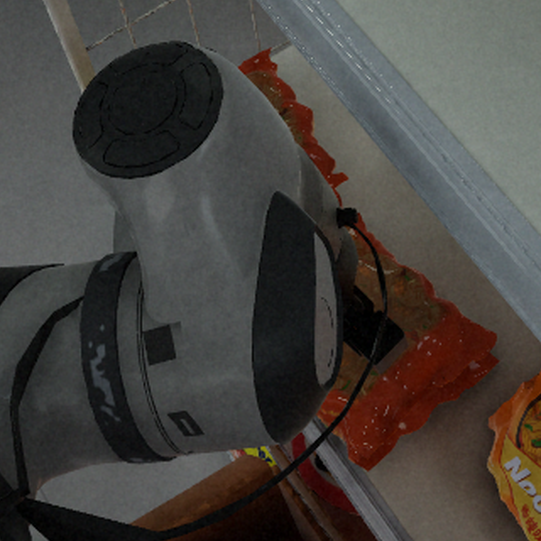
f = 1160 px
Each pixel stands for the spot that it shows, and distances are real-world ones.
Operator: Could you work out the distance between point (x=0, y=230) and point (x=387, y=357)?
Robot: about 1.390 metres
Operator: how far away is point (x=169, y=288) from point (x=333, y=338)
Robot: about 0.089 metres
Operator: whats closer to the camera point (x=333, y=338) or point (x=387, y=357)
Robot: point (x=333, y=338)
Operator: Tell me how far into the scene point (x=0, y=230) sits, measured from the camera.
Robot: about 1.992 metres
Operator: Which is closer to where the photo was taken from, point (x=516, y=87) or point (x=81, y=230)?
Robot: point (x=516, y=87)
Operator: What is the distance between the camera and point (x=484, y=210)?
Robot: about 0.484 metres
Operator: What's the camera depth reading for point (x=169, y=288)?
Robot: about 0.487 metres
